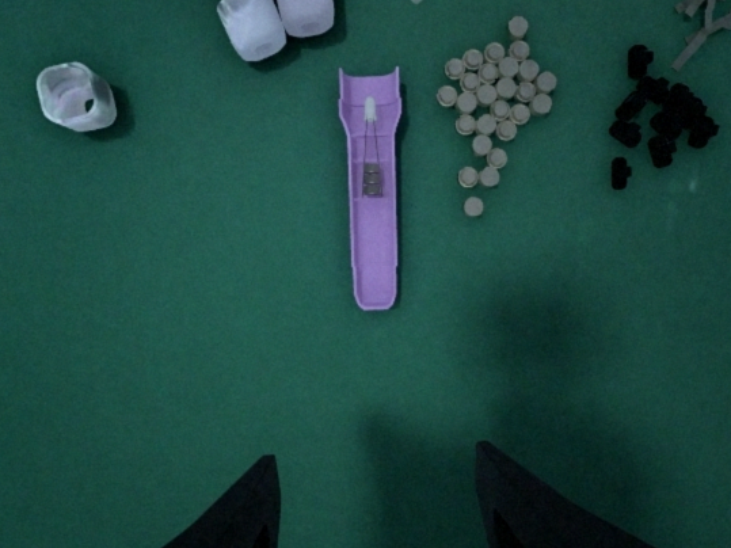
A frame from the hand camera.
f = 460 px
> In this photo, does pixel (537, 288) lie less than 30 cm from the point the shot was taken from?
(A) Yes
(B) No
A
> Pixel (511, 54) is how far from the camera?
(A) 17 cm
(B) 11 cm
A
> nearer the camera? pixel (711, 361) or the white cap located at (297, 14)
(A) pixel (711, 361)
(B) the white cap located at (297, 14)
B
> How far back from the lens is the purple shell located at (369, 179)?
(A) 17 cm
(B) 74 cm
(C) 156 cm
(D) 35 cm
A
> Measure the straight-line distance from the white cap located at (297, 14) to the purple shell located at (369, 179).
(A) 1 cm
(B) 2 cm
(C) 6 cm
(D) 3 cm
C
> Tell me if pixel (217, 338) is beyond 10 cm from the camera.
(A) Yes
(B) No
A
> How far does pixel (441, 501) lie from the point of view of this shot?
(A) 18 cm
(B) 38 cm
(C) 9 cm
A
